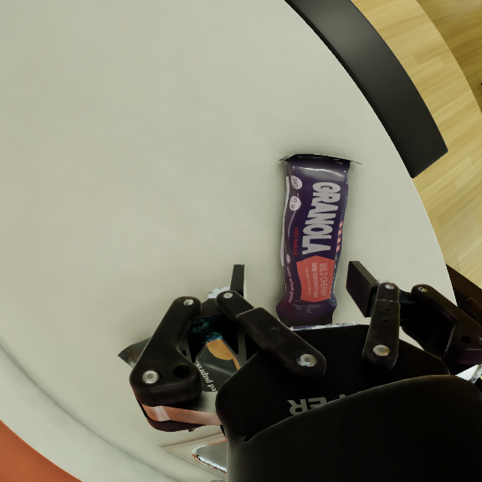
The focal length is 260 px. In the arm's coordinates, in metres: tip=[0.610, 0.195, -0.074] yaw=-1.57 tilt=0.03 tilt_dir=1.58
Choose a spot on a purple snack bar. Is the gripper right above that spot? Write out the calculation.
Purple snack bar: pixel (305, 202)
Going straight down, the gripper lands at: (293, 261)
Gap right in the image ≈ 0.008 m
Gap up in the image ≈ 0.045 m
Image right, in the arm's axes = (cos(yaw), sin(yaw)) = (cos(-1.57), sin(-1.57)) = (0.001, -1.000)
Image up, in the arm's axes = (-sin(yaw), cos(yaw)) = (1.000, 0.001)
Move = gap right × image right + gap up × image up = 0.008 × (0.001, -1.000) + 0.045 × (1.000, 0.001) = (0.045, -0.008) m
New position = tip + move = (0.610, 0.195) + (0.045, -0.008) = (0.655, 0.187) m
Length of the move = √(0.045² + (-0.008)²) = 0.046 m
Lined up (within 0.02 m)? 0.046 ≥ 0.02, so no
